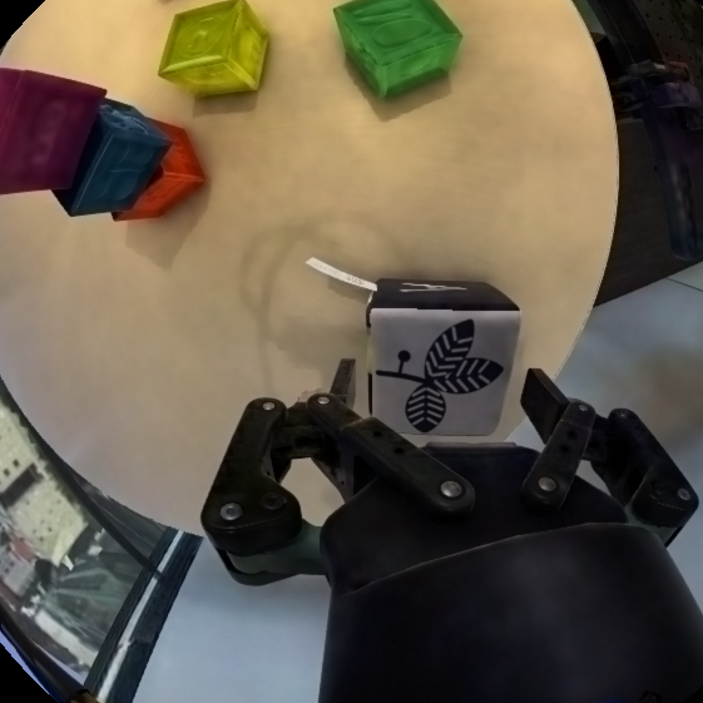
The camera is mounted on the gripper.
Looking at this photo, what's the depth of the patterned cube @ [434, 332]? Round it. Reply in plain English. Roughly 16 cm.
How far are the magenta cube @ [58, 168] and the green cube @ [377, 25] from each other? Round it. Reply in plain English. Best guess: 19 cm.
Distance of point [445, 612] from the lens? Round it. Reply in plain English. It's 3 cm away.
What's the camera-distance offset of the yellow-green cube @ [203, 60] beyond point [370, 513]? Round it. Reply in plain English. Estimated 6 cm.
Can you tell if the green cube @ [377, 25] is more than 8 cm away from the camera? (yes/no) yes
